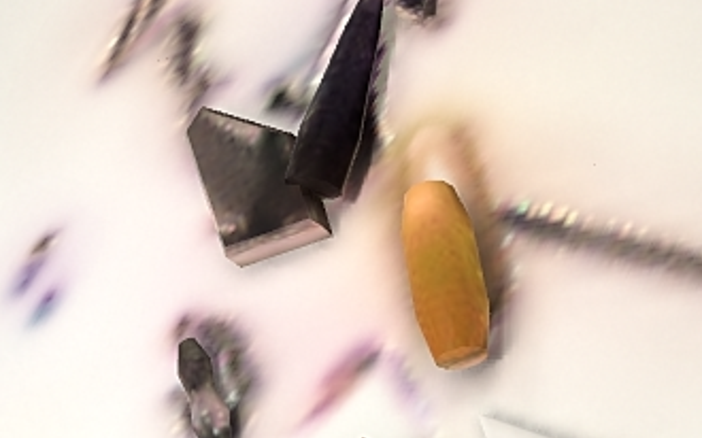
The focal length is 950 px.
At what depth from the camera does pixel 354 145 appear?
1.986 ft

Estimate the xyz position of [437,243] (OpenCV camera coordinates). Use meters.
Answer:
(0.048, 0.013, 0.518)

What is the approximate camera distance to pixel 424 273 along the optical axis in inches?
20.23

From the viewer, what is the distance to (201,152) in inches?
26.00

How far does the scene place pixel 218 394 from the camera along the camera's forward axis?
0.581 meters

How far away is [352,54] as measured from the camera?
0.626m

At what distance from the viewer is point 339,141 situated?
0.599 meters

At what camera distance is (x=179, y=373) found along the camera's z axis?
59.7 cm

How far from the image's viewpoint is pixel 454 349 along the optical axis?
1.616 feet

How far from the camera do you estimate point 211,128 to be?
0.666m
